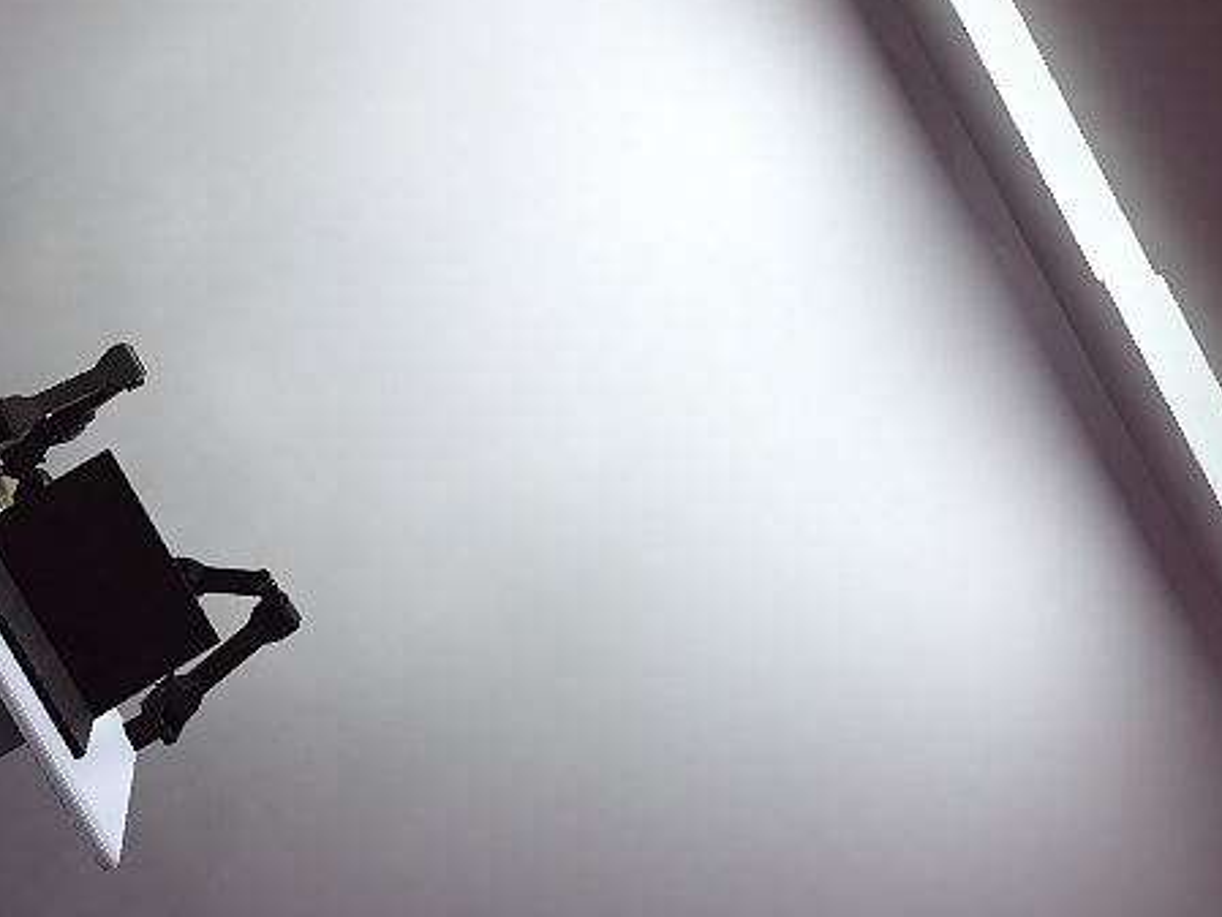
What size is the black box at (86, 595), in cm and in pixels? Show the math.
Actual size: about 38.0 cm
Edges: (27, 495), (142, 690)
Apparent size = sqrt((142 - 27)^2 + (690 - 495)^2) = 226 px
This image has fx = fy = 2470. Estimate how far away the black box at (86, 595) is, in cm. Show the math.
Distance from the camera = focal length * actual size / apparent size = 2470 * 38.0 / 226 = 415.3 cm
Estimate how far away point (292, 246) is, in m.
5.349
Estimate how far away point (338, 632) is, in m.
5.411
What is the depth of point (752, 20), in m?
5.358
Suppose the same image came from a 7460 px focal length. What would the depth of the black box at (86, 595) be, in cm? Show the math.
Distance from the camera = focal length * actual size / apparent size = 7460 * 38.0 / 226 = 1254.3 cm
